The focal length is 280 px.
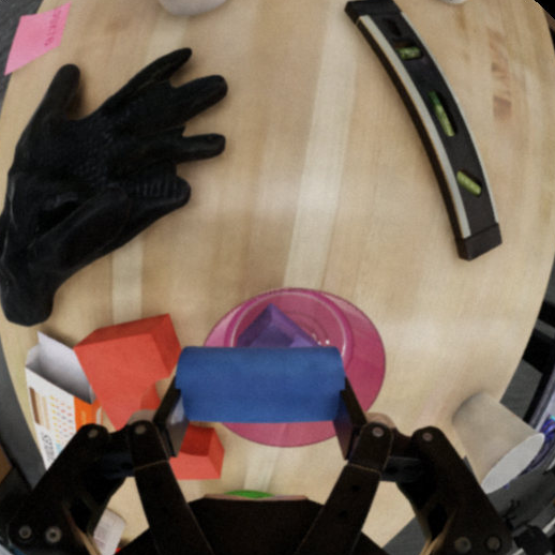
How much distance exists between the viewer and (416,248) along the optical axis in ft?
0.63

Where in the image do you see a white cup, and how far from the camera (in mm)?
(488, 452), 162 mm

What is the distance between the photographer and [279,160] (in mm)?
176

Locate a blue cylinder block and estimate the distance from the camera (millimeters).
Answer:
(237, 386), 112 millimeters

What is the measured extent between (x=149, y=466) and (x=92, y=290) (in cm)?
17.9

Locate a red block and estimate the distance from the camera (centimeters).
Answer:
[110, 363], 16.7 centimeters

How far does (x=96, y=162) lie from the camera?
0.457 feet

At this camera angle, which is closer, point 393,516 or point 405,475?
point 405,475

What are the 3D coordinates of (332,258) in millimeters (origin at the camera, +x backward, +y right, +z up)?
(-193, 39, 13)

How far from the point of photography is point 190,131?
169 mm

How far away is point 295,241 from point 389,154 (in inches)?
3.72

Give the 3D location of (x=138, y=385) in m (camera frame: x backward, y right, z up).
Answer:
(-0.171, -0.099, -0.075)

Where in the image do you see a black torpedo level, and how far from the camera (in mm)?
(424, 105), 152 mm

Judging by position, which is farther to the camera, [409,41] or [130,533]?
[130,533]

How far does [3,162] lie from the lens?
0.16 m

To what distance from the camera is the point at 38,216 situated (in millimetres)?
128

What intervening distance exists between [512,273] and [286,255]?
0.22m

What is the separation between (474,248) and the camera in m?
0.18

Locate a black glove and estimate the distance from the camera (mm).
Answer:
(65, 199), 126 mm

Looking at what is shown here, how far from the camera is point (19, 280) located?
0.14 m

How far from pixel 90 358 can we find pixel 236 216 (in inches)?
5.82

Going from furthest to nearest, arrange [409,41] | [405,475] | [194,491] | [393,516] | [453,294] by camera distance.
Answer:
[393,516] → [194,491] → [453,294] → [409,41] → [405,475]
